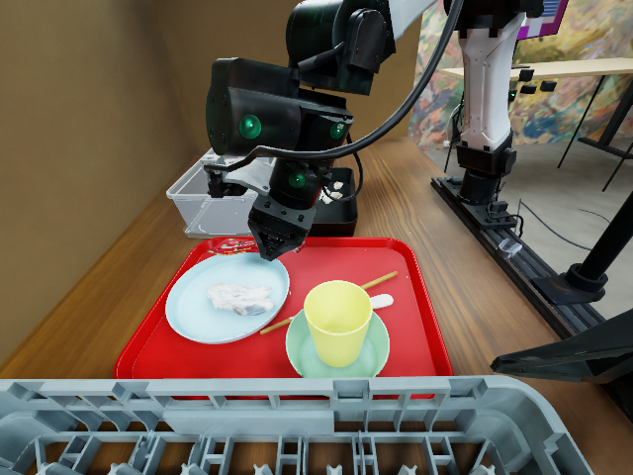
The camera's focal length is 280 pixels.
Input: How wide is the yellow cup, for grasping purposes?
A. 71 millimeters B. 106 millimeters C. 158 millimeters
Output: A. 71 millimeters
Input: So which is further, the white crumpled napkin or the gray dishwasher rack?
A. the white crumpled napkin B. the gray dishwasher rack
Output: A. the white crumpled napkin
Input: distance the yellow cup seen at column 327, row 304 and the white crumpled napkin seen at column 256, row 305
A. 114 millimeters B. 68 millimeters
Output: A. 114 millimeters
